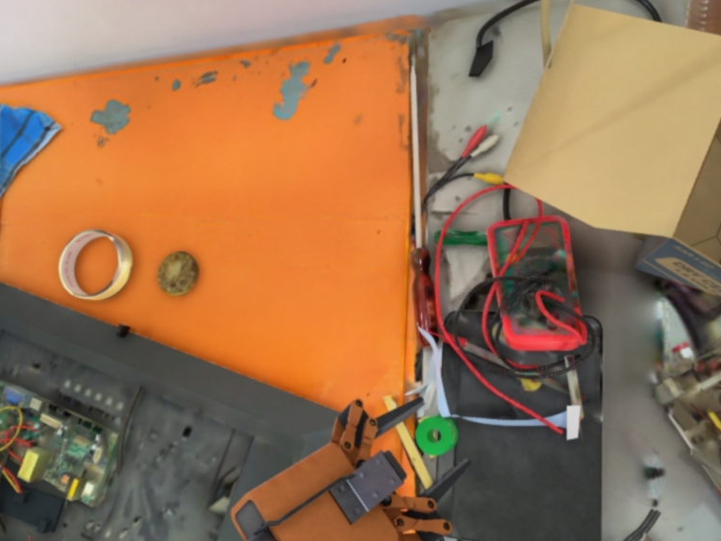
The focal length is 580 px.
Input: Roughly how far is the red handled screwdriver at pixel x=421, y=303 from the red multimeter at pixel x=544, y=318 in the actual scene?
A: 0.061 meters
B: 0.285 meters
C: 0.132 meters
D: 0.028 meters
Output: C: 0.132 meters
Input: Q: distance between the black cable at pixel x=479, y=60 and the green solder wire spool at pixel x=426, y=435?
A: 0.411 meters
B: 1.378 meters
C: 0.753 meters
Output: A: 0.411 meters
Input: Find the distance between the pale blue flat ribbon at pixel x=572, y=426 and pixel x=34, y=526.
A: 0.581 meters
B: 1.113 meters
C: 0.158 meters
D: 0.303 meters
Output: A: 0.581 meters
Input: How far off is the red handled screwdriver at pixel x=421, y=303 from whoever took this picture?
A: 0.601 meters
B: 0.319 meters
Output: A: 0.601 meters
